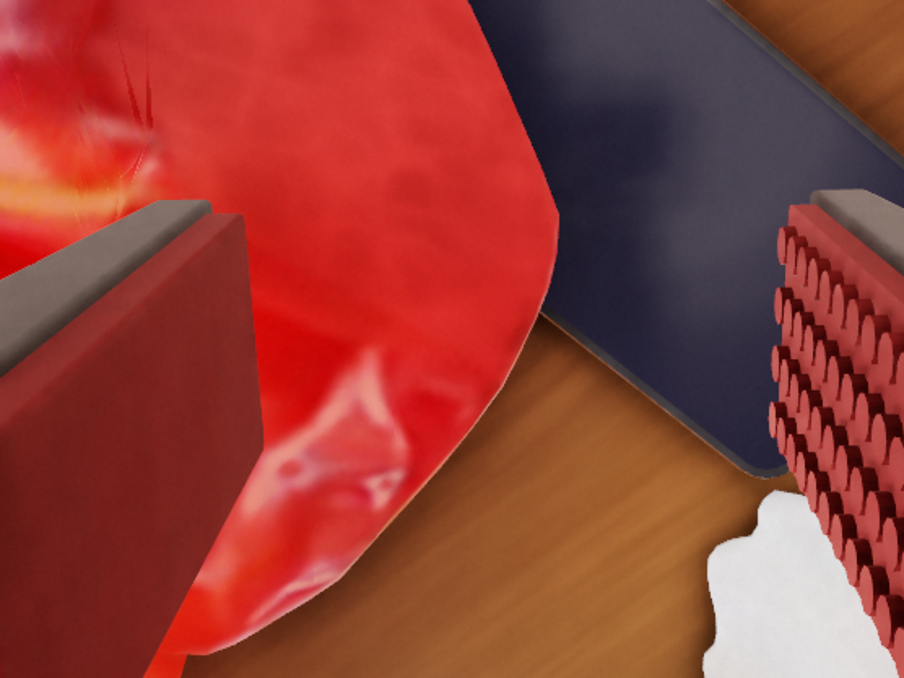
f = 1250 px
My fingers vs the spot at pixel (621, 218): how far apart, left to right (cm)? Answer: 2.1 right
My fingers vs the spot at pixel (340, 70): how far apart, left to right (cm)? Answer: 3.3 left
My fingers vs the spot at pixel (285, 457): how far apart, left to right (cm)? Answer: 4.6 left
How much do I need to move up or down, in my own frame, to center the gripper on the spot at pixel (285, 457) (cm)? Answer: 6.2 down
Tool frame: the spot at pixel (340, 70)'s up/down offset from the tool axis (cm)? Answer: 1.1 up
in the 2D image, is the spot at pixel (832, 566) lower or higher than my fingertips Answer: lower
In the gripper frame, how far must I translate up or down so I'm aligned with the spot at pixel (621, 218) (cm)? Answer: 2.0 down
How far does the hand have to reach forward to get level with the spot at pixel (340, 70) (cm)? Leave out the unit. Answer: 13.8
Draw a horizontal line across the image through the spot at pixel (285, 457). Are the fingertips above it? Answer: yes
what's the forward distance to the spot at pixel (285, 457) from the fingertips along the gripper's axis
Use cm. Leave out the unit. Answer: 12.4
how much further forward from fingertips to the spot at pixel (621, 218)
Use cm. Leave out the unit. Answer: 15.0
